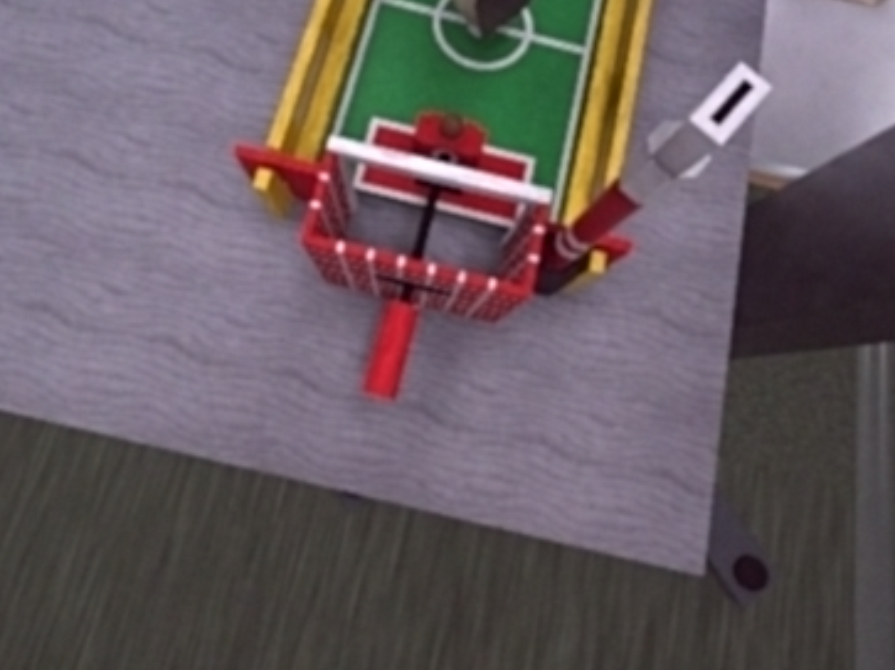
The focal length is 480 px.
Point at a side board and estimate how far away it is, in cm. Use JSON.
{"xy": [625, 52], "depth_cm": 24.7}
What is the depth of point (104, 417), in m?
0.230
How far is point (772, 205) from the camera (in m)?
0.399
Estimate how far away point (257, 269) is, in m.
0.248
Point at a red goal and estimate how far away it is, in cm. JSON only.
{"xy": [321, 247], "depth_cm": 18.3}
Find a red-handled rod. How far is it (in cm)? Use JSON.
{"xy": [385, 387], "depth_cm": 19.4}
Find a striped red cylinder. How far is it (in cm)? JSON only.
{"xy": [578, 242], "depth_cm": 18.5}
